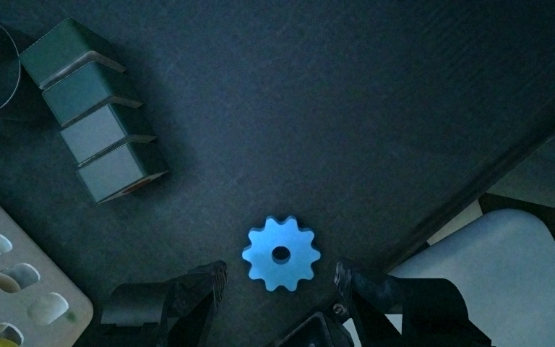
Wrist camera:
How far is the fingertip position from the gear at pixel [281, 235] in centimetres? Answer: 3 cm
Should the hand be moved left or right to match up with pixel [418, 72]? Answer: Right
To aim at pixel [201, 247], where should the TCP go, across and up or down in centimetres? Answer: Left 6 cm; up 0 cm
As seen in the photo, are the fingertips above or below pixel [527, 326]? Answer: Above
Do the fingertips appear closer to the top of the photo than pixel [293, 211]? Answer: No
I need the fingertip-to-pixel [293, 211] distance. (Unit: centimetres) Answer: 4 cm
